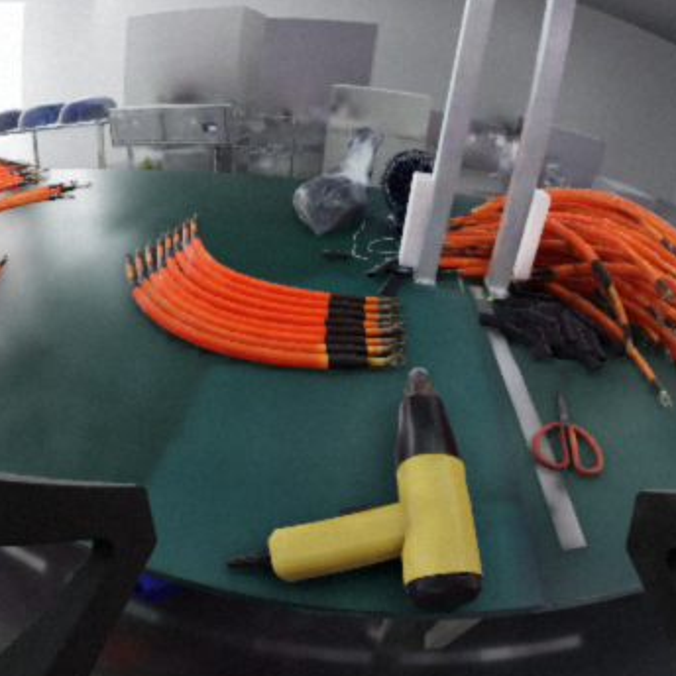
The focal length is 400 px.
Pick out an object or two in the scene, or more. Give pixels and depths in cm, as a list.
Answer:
- white beams (533, 211): 62.4 cm
- yellow heat gun (443, 545): 27.9 cm
- orange cable (154, 313): 57.5 cm

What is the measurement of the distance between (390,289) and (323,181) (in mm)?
436

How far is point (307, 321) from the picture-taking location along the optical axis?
58.9 centimetres

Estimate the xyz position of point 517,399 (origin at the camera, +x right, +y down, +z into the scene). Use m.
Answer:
(0.235, 0.087, 0.495)

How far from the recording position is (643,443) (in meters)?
0.42

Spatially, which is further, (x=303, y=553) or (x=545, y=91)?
(x=545, y=91)

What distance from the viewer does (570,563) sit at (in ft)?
1.01

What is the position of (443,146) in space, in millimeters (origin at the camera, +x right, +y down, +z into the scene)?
(165, -311, 587)

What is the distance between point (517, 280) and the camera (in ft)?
2.36

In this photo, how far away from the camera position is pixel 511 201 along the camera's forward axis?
2.063 feet

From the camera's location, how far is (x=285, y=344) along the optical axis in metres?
0.54

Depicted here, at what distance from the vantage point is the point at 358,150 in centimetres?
106.4

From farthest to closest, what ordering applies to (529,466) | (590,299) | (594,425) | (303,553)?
(590,299)
(594,425)
(529,466)
(303,553)

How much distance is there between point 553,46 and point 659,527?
69.9 cm

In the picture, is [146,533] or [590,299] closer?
[146,533]

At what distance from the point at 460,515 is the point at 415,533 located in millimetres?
40

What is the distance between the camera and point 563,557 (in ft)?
1.03

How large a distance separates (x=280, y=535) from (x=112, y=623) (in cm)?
27.8
